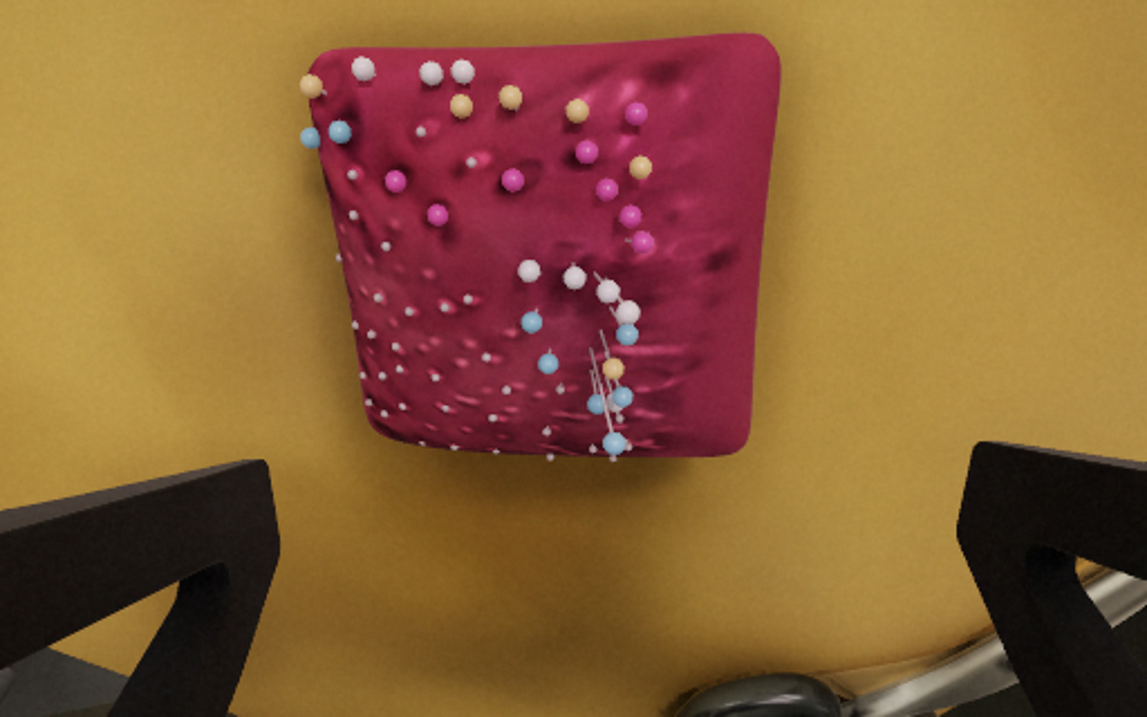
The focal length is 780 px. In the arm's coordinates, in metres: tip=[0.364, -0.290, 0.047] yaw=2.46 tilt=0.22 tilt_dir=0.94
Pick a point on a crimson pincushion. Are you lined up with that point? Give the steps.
Crimson pincushion: pixel (480, 184)
Where the gripper would land: (600, 311)
Gap right in the image ≈ -0.020 m
Gap up in the image ≈ 0.024 m
Image right, in the arm's axes = (cos(yaw), sin(yaw)) = (cos(2.46), sin(2.46)) = (-0.777, 0.630)
Image up, in the arm's axes = (-sin(yaw), cos(yaw)) = (-0.630, -0.777)
Move = gap right · image right + gap up · image up = -0.020 · (-0.777, 0.630) + 0.024 · (-0.630, -0.777) = (0.000, -0.031) m
Target = tip + move = (0.364, -0.290) + (0.000, -0.031) = (0.364, -0.321) m
Length of the move = √(0.000² + (-0.031)²) = 0.031 m
Lined up (within 0.02 m)? 0.031 ≥ 0.02, so no
